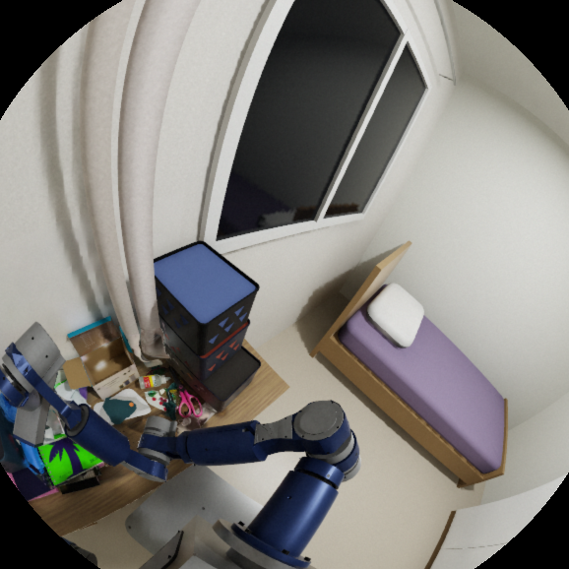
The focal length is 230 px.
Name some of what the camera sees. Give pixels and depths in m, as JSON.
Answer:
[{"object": "beige curtain", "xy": [94, 135], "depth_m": 0.175}]

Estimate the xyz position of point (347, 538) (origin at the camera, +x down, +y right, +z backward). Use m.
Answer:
(1.573, 0.383, -0.752)

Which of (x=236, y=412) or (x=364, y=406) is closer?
(x=236, y=412)

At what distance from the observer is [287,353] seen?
173.6cm

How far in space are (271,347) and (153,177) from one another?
1599mm

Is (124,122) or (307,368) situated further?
(307,368)

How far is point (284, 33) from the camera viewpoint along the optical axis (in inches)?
11.21

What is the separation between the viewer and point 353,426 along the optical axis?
1415mm

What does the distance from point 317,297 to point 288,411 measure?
0.990 meters

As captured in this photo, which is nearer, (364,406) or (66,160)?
(66,160)

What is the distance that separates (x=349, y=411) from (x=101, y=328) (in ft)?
5.417

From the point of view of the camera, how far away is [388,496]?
101.5 cm

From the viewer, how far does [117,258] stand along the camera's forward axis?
1.045 feet

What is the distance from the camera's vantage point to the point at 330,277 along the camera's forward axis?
6.045 ft

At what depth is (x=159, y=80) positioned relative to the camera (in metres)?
0.176

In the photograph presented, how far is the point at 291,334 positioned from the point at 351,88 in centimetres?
172.7

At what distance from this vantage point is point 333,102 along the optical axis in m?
0.539

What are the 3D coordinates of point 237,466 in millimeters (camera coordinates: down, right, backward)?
(1041, -274, -1018)
